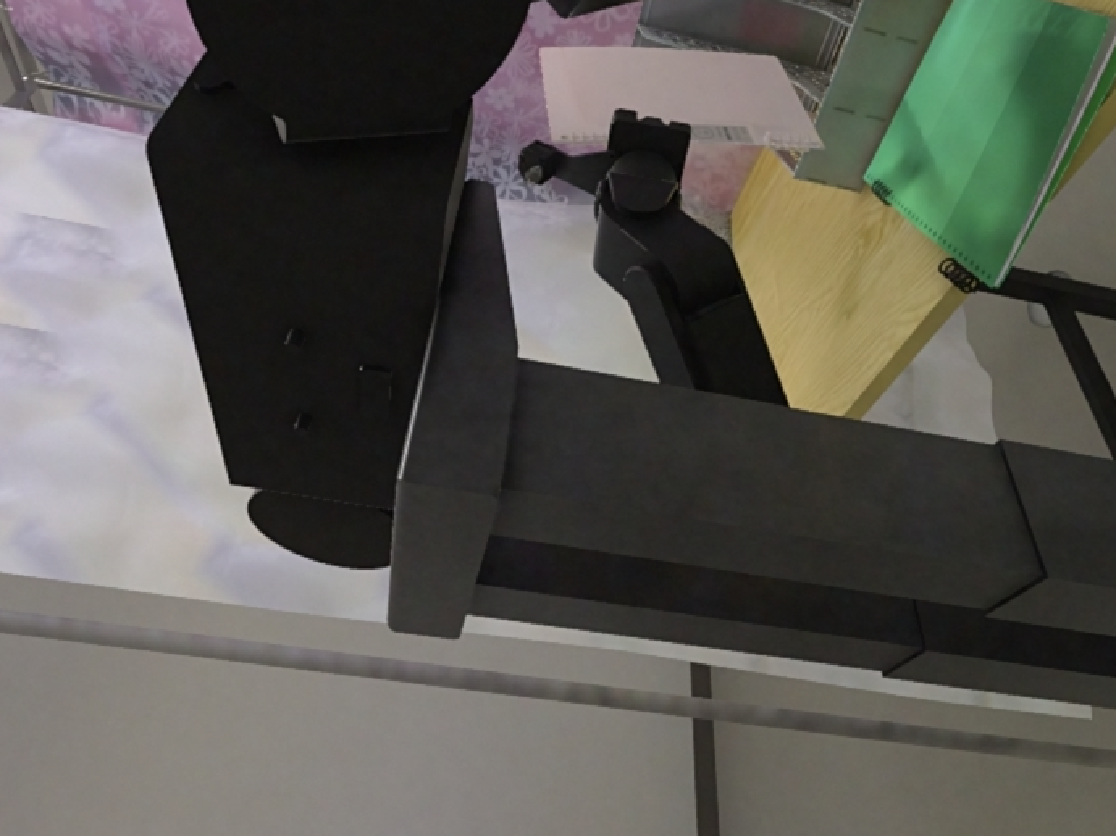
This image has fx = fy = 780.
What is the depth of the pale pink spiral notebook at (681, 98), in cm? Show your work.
True size ~ 26.0 cm
Edge pixels: (546, 95), (800, 101)
Size in the image = sqrt((800 - 546)**2 + (101 - 95)**2) = 254 px
Distance from the camera = focal length * true size / size in the image = 780 * 26.0 / 254 = 79.8 cm
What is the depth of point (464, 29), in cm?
29.1
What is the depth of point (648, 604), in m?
0.399
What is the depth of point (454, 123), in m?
0.345
